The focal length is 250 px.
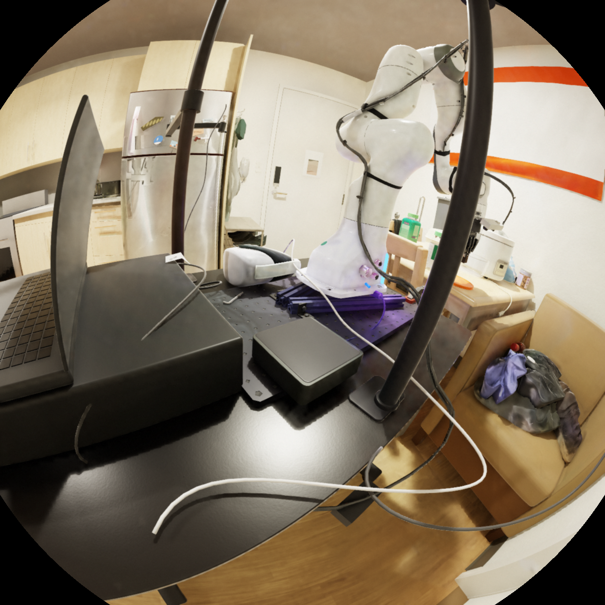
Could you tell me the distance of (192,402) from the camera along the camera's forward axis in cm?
25.4

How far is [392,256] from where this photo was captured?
102.8 centimetres

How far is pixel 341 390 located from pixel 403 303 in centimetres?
37.5

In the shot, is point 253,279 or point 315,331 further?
point 253,279

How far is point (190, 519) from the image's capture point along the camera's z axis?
14.5 centimetres

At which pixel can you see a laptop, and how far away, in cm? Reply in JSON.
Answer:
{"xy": [46, 351], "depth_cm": 14.6}

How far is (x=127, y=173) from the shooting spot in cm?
120.9

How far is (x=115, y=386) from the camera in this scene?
0.177m

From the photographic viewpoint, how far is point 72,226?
162 millimetres

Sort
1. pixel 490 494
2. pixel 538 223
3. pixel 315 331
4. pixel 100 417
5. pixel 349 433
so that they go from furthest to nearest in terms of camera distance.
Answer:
pixel 538 223, pixel 490 494, pixel 315 331, pixel 349 433, pixel 100 417

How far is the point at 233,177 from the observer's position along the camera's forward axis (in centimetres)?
189.6

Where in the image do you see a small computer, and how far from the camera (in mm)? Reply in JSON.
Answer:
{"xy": [292, 361], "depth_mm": 302}

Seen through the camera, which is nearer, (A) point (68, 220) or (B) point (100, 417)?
(A) point (68, 220)

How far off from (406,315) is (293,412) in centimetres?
38.8

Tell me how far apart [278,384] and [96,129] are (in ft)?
1.261

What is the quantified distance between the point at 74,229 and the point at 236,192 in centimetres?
201.5

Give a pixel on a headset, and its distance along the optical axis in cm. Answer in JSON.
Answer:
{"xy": [250, 261], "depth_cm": 50.6}

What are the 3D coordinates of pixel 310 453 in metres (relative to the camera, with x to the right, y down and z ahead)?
(0.009, 0.166, 0.238)

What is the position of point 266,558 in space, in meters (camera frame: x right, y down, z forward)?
(-0.120, 0.851, 0.497)

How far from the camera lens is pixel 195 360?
0.234 meters
